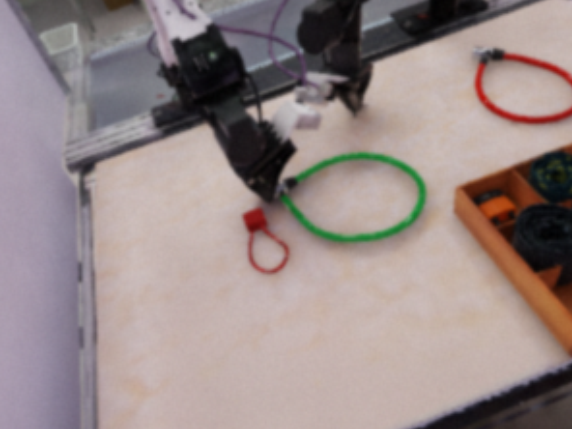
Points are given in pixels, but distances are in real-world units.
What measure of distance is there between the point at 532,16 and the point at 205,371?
3.293 ft

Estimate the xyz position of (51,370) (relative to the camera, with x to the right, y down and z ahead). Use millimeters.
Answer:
(-335, 222, 683)

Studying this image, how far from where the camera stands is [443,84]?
0.969m

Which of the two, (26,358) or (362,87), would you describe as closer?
(26,358)

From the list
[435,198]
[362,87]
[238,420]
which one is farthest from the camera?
[362,87]

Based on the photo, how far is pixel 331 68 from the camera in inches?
34.15

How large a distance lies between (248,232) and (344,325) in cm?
23.7

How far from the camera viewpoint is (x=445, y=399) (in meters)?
0.570

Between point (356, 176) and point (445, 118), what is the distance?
212mm

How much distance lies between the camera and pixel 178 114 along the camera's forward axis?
1058 millimetres

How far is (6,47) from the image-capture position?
0.975 metres

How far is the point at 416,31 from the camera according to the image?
3.626ft

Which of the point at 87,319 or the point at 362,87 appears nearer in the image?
the point at 87,319

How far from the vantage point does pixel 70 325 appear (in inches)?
31.23

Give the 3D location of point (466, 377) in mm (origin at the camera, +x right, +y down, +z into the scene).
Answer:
(215, 195, 581)

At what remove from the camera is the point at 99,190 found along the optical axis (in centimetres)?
95.5

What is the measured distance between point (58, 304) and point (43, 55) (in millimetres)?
697

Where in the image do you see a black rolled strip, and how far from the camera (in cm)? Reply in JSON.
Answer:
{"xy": [543, 248], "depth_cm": 59.1}
